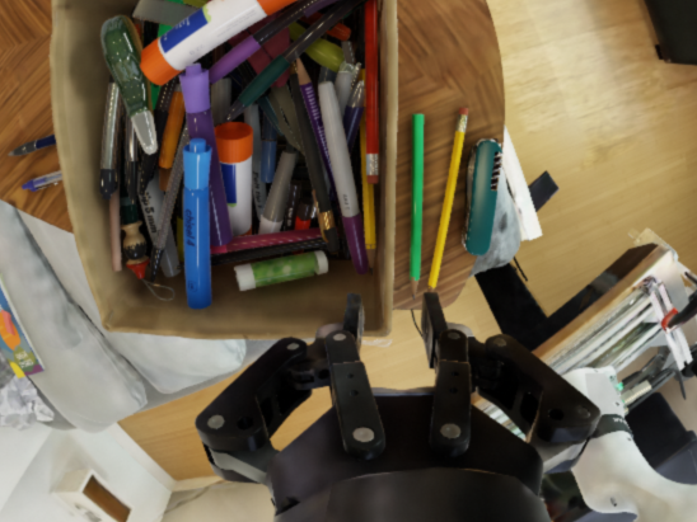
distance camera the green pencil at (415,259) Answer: 0.316 meters
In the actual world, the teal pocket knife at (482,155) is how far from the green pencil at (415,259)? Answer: 0.100 meters
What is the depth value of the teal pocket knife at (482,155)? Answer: 0.268 meters
